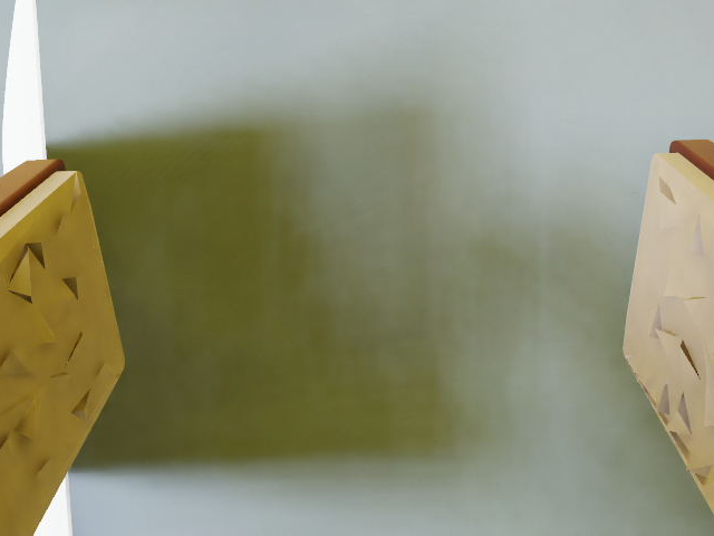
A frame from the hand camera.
depth of the spot at (623, 439): 142 mm.
depth of the spot at (657, 455): 140 mm.
depth of the spot at (269, 185): 170 mm.
depth of the spot at (293, 338): 169 mm.
